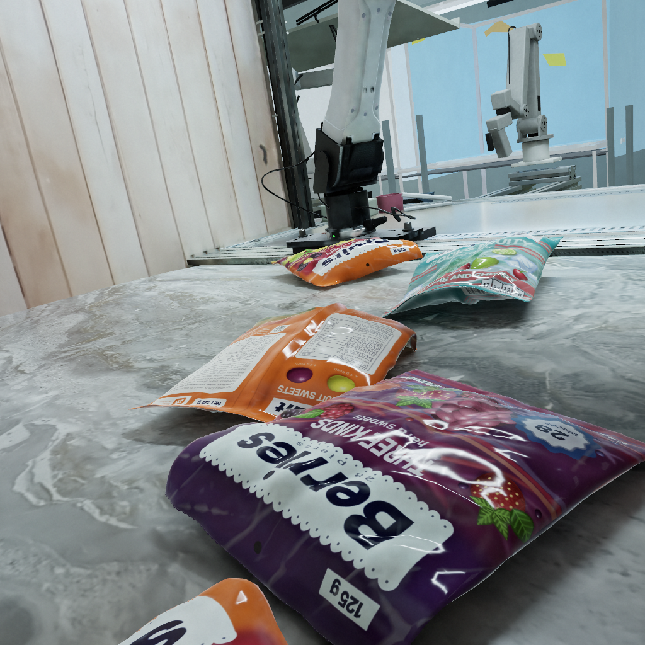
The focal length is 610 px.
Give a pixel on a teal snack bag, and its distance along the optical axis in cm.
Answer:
[503, 270], 44.6 cm

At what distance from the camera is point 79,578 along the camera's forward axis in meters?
0.213

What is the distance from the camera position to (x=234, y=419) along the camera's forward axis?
330mm

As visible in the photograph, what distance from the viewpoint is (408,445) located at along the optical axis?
0.206 metres

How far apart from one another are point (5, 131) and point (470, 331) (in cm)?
70.8

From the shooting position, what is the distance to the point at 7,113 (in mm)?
820

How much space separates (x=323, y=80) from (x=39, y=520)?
1253 mm

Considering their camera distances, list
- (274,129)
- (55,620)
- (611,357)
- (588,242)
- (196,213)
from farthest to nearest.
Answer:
(274,129)
(196,213)
(588,242)
(611,357)
(55,620)

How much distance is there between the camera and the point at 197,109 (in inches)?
41.77

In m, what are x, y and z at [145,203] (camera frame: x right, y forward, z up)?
(-0.285, 0.988, 0.191)

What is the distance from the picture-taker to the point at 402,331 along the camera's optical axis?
0.370 meters

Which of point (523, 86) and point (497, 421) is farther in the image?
point (523, 86)

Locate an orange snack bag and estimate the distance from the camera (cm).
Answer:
[361,341], 34.7 cm

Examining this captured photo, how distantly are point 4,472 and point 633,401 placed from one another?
1.003ft

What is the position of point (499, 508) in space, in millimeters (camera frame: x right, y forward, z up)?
(52, 179, -54)

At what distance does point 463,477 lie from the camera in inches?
7.45

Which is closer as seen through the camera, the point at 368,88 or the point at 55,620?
the point at 55,620

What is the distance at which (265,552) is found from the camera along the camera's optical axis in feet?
0.631

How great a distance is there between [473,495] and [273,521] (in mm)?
63
